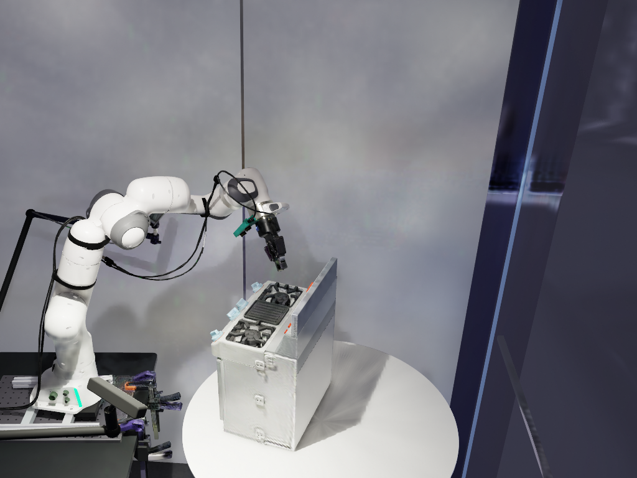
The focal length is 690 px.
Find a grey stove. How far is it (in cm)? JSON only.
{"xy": [258, 356], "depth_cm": 202.4}
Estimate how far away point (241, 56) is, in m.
2.471
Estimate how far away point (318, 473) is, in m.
2.089
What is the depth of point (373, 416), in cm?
231.8
